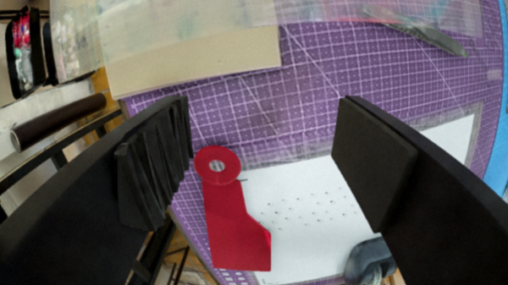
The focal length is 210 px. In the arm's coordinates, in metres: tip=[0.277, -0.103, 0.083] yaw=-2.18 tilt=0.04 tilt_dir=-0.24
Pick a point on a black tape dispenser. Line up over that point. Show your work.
Black tape dispenser: at (377, 260)
Where the gripper would land: (261, 94)
Gap right in the picture ≈ 0.139 m
Gap up in the picture ≈ -0.176 m
Picture right, in the arm's axes = (cos(yaw), sin(yaw)) = (cos(-2.18), sin(-2.18)) = (-0.572, -0.820)
Picture up, in the arm's axes = (-sin(yaw), cos(yaw)) = (0.820, -0.572)
Move = gap right × picture right + gap up × picture up = 0.139 × (-0.572, -0.820) + (-0.176) × (0.820, -0.572) = (-0.224, -0.013) m
Goal = tip + move = (0.277, -0.103) + (-0.224, -0.013) = (0.053, -0.116) m
Length of the move = √((-0.224)² + (-0.013)²) = 0.224 m
Already lined up (within 0.02 m)? 0.224 ≥ 0.02, so no
